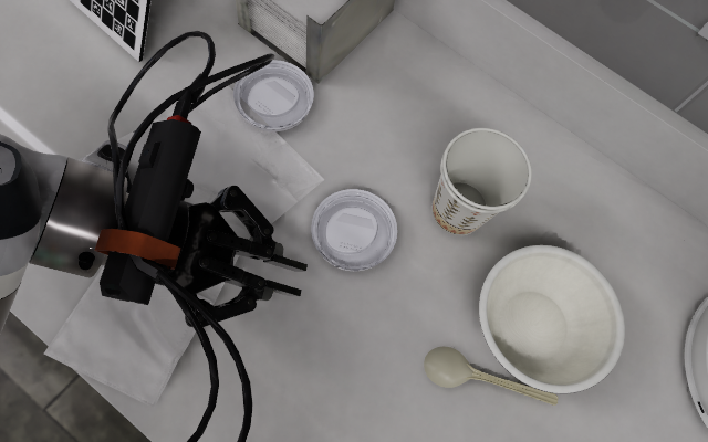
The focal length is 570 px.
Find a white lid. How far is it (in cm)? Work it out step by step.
Pixel: (349, 233)
Opposite edges: (324, 200), (383, 259)
Size in pixels = √((383 - 324)² + (259 - 200)²) = 83 px
Real size ≈ 9.7 cm
Depth = focal length · real size / size in pixels = 570 · 9.7 / 83 = 66.6 cm
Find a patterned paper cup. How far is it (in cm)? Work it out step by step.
Pixel: (500, 172)
Opposite edges: (451, 141), (497, 214)
Size in pixels = √((497 - 451)² + (214 - 141)²) = 86 px
Real size ≈ 8.7 cm
Depth = focal length · real size / size in pixels = 570 · 8.7 / 86 = 57.7 cm
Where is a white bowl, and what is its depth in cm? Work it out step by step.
Pixel: (573, 337)
Opposite edges: (552, 245), (552, 393)
Size in pixels = 393 - 245 = 148 px
Real size ≈ 15.5 cm
Depth = focal length · real size / size in pixels = 570 · 15.5 / 148 = 59.7 cm
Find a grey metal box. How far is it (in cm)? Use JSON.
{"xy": [330, 40], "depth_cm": 67.0}
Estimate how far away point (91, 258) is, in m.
0.428
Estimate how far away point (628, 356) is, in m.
0.637
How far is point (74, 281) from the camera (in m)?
0.613
